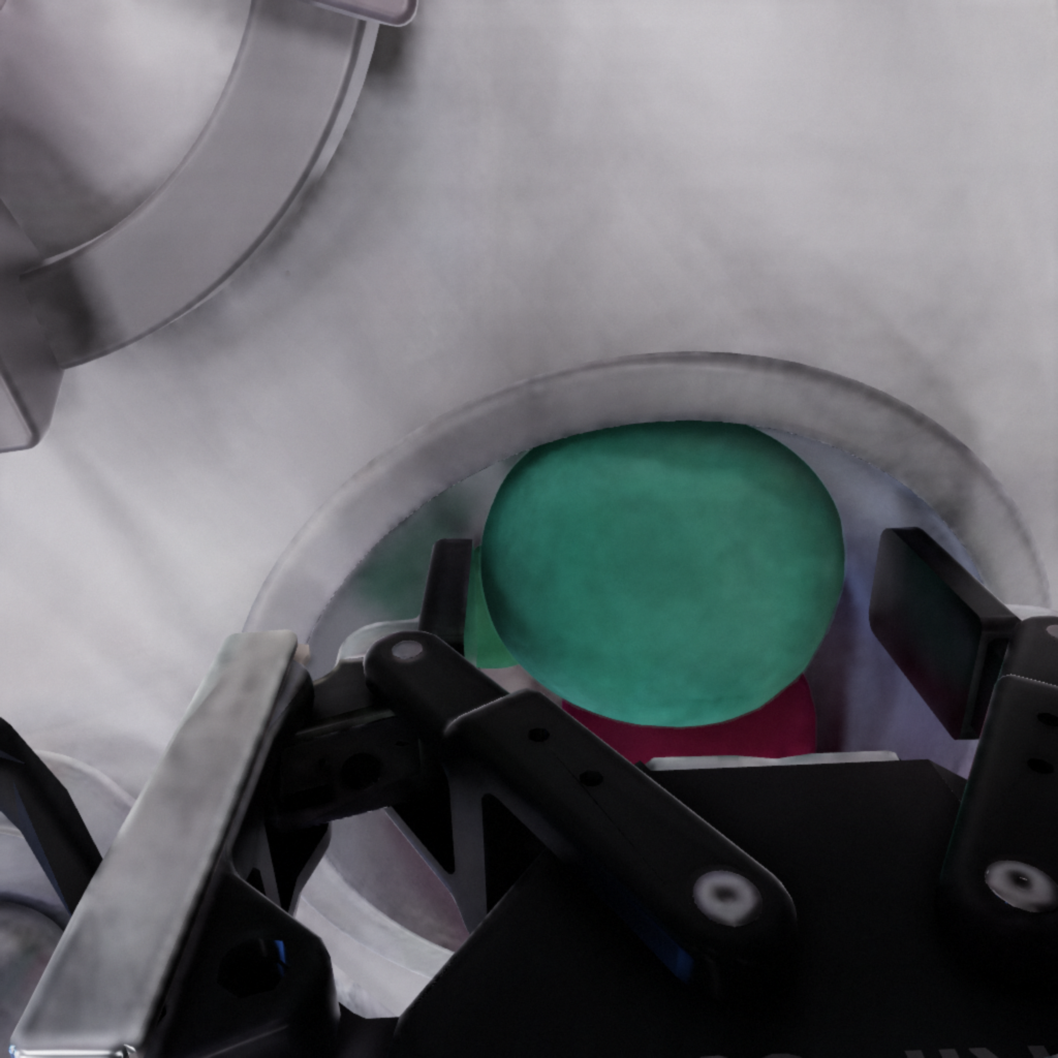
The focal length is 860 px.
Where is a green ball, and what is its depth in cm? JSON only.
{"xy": [694, 557], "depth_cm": 13.5}
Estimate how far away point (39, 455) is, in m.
0.136
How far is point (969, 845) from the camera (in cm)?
7.8
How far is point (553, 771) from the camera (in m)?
0.088
